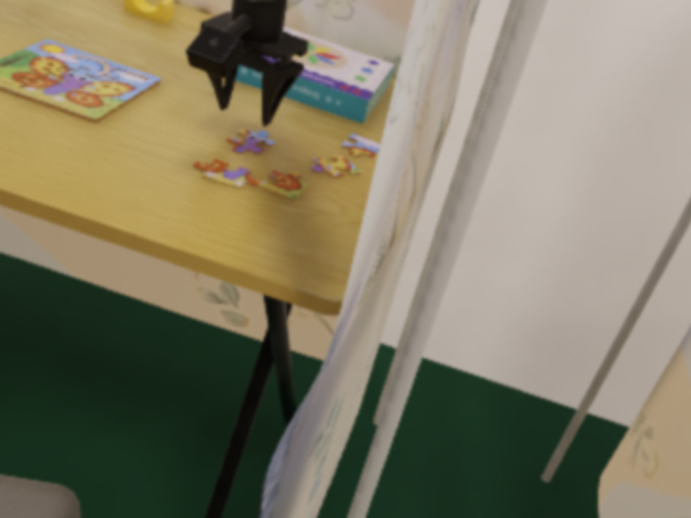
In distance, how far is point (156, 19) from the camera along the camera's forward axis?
1.179 m

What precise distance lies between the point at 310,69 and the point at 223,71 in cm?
29.1

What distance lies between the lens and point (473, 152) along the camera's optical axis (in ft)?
2.040

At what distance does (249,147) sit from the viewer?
92.1 centimetres

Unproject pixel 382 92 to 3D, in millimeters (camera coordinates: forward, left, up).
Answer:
(1138, -56, 242)

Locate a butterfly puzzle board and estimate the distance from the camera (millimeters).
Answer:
(95, 93), 944 millimeters

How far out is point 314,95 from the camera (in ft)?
3.450

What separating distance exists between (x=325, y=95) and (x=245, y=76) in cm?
10.9

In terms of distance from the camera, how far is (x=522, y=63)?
57.8 cm

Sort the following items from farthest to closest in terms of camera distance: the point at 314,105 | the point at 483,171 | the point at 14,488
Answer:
the point at 14,488, the point at 314,105, the point at 483,171

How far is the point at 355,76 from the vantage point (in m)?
1.091

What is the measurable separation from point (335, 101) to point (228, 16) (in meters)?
0.192

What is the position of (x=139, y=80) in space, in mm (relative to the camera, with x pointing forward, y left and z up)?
(999, 247, 217)

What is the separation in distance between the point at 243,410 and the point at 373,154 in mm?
450

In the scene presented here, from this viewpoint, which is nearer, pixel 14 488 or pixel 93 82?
pixel 93 82

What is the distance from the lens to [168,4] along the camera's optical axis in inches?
46.18

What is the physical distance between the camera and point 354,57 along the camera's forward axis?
115.1 cm
